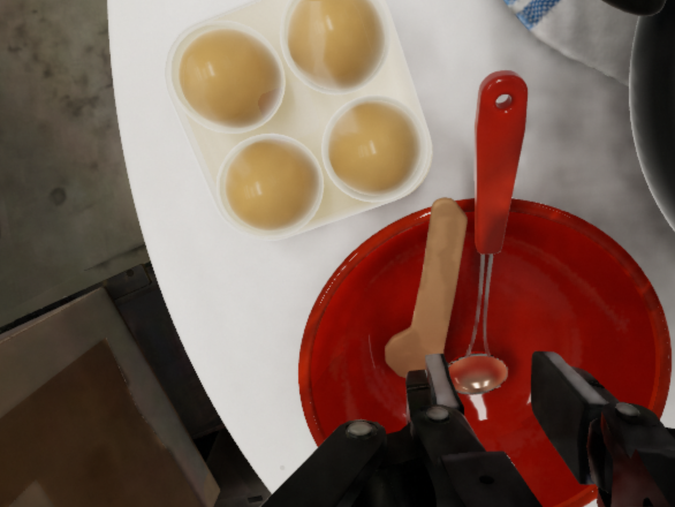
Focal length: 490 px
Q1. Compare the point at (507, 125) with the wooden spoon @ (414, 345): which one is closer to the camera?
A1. Going with the point at (507, 125).

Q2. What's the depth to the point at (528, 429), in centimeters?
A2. 26.0 cm.

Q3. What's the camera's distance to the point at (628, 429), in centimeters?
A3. I'd estimate 10.6 cm.

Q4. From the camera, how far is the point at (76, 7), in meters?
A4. 0.903 m or so.

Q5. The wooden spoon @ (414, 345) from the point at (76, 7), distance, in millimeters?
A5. It comes to 965 mm.

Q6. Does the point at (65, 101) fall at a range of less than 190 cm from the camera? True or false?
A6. True

